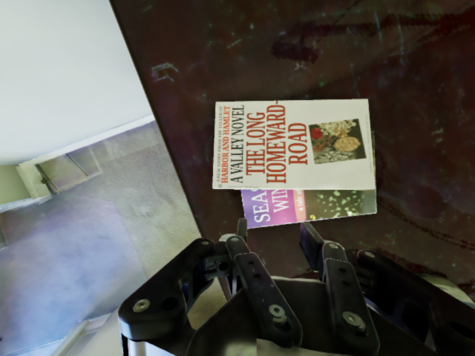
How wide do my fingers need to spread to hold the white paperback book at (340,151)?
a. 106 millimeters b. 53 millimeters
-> a. 106 millimeters
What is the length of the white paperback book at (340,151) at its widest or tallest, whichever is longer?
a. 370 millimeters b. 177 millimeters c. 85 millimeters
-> b. 177 millimeters
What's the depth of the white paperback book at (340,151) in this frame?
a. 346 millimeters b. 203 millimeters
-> b. 203 millimeters
